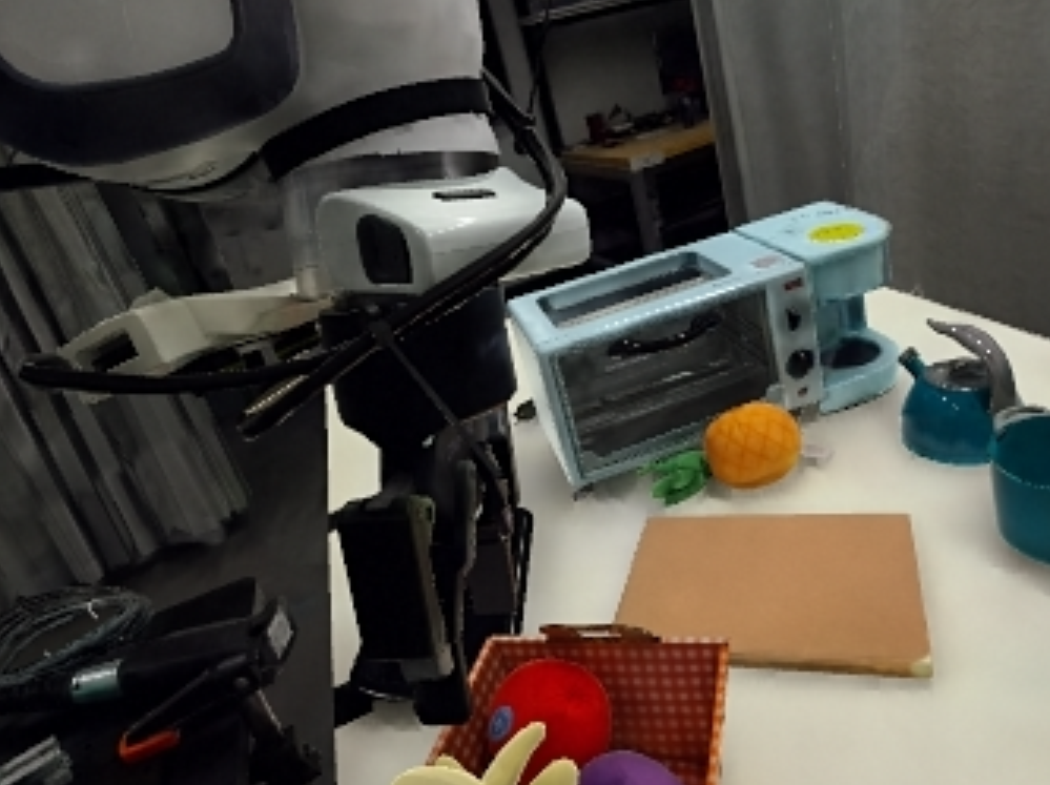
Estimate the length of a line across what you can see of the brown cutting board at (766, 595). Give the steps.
True size ≈ 25.0 cm
Edges: (621, 595), (920, 595)
Apparent size = 920 − 621 = 299 px
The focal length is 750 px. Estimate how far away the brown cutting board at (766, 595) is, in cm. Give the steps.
Distance from the camera = focal length × true size ÷ apparent size = 750 × 25.0 ÷ 299 = 62.7 cm
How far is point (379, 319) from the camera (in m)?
0.200
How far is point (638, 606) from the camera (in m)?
0.664
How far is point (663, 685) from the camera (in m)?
0.515
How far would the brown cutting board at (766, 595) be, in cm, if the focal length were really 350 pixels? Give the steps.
Distance from the camera = focal length × true size ÷ apparent size = 350 × 25.0 ÷ 299 = 29.3 cm
